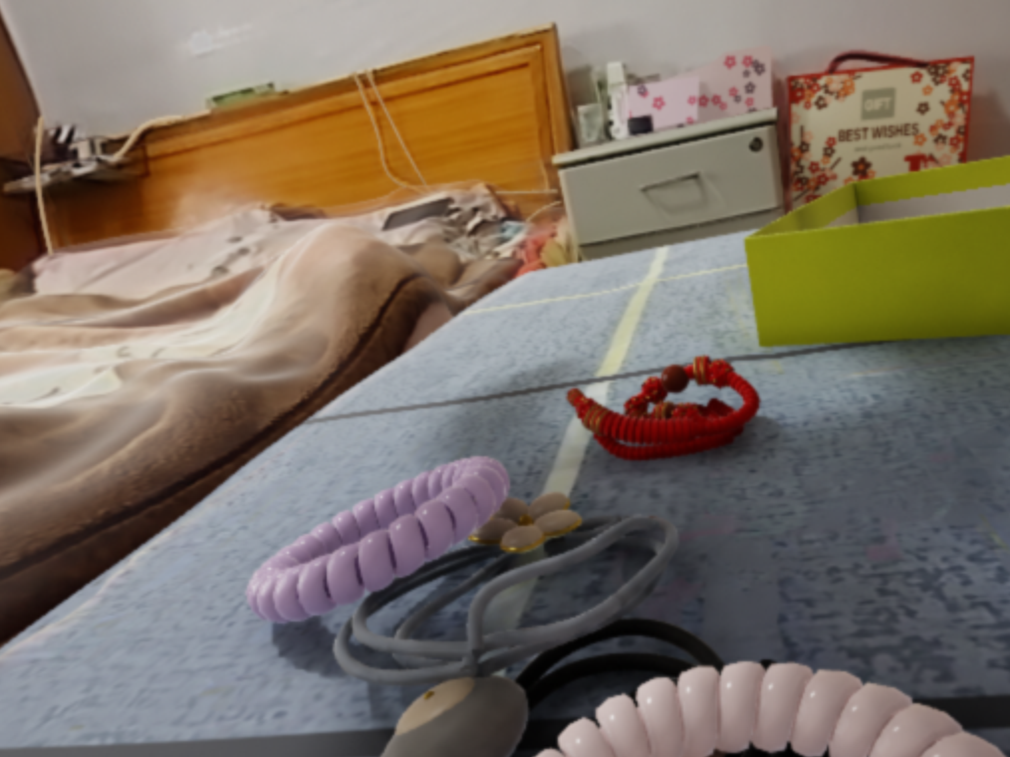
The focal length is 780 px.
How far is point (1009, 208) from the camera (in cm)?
20.9
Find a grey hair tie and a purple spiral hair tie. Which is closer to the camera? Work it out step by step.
Grey hair tie: at (574, 536), depth ≈ 14.8 cm
Purple spiral hair tie: at (363, 558), depth ≈ 12.8 cm
Comparison: 12.8 < 14.8
Closer: purple spiral hair tie
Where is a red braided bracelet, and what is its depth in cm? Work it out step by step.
Pixel: (708, 431)
Opposite edges: (591, 432), (754, 390)
Size in the image = sqrt((754 - 591)^2 + (432 - 390)^2) = 168 px
True size ≈ 4.1 cm
Depth = focal length * true size / size in the image = 780 * 4.1 / 168 = 19.0 cm
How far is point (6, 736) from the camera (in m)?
0.133
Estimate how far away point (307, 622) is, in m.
0.148
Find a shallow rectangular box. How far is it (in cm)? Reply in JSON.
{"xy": [907, 238], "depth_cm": 22.5}
